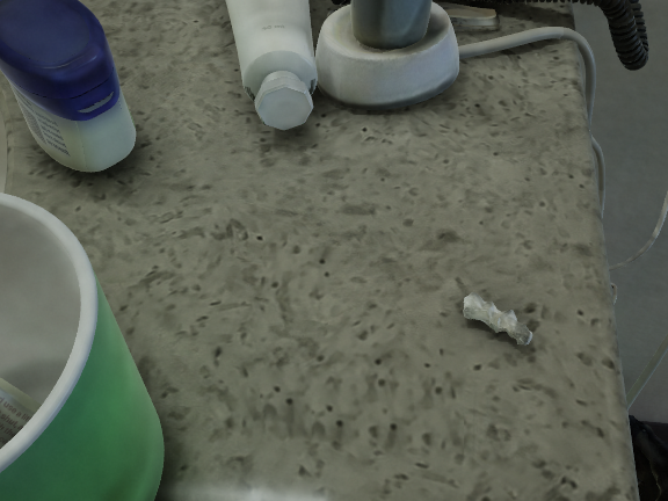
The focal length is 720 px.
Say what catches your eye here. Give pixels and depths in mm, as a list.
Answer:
- charger cable (554, 31): 320 mm
- white round charger (360, 79): 287 mm
- crumpled scrap (486, 310): 235 mm

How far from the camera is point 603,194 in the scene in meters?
0.39

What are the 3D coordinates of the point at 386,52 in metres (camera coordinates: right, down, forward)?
(0.021, -0.078, 0.283)

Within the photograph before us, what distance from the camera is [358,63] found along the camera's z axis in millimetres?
283

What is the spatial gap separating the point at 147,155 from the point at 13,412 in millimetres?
148

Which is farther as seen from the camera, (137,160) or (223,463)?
(137,160)

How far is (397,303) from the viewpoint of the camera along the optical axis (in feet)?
0.81

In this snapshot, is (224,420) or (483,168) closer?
(224,420)

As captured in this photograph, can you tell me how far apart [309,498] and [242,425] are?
0.100 feet

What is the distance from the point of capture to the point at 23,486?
0.14 m

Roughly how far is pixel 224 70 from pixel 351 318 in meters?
0.14

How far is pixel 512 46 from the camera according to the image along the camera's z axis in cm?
31.7

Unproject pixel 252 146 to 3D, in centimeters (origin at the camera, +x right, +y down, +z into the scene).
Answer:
(-3.3, -4.2, 29.0)

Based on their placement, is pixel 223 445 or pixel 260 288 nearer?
pixel 223 445

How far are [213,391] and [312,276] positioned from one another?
53mm

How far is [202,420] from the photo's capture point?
0.22 metres

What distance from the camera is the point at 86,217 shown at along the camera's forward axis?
10.66 inches

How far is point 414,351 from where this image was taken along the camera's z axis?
0.23 meters
